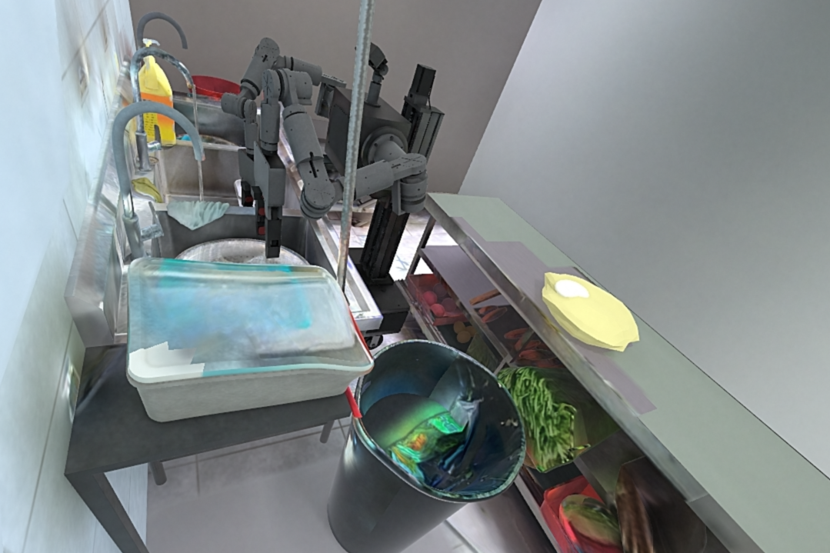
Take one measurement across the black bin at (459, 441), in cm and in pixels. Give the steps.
Actual span ≈ 63.0 cm
Edge pixels: (408, 546), (458, 350)
Apparent span = √((458 - 408)² + (546 - 350)²) = 202 px
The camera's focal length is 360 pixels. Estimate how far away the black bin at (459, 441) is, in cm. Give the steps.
Depth = focal length · actual span / apparent span = 360 · 63.0 / 202 = 112.3 cm
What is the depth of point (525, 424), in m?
1.29
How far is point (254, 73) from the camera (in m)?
1.27
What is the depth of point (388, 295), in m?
1.80
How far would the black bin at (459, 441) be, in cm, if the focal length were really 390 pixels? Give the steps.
Depth = focal length · actual span / apparent span = 390 · 63.0 / 202 = 121.6 cm
